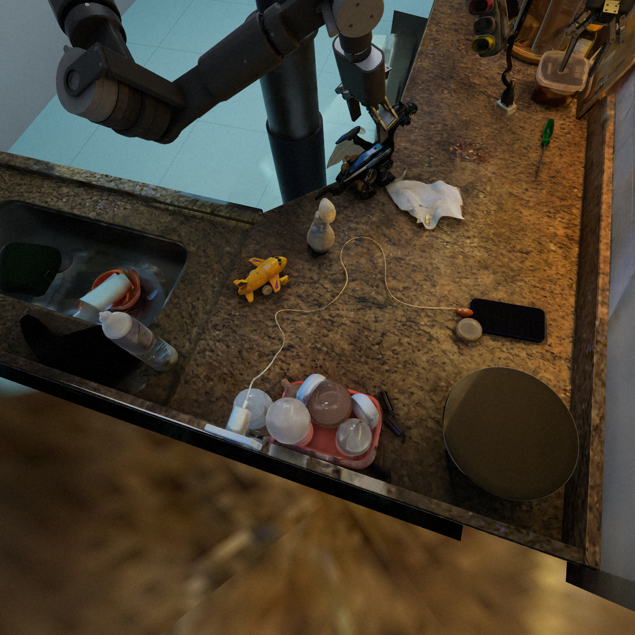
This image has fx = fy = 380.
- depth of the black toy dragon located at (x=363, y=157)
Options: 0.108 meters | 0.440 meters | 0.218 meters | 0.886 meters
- 0.886 meters
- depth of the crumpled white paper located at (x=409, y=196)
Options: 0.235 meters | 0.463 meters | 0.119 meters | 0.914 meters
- 0.914 meters
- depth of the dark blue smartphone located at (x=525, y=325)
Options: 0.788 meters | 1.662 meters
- 0.788 meters
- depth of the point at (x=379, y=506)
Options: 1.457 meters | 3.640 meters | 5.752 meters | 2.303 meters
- 1.457 meters
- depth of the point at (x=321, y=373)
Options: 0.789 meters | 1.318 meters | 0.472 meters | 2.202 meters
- 0.789 meters
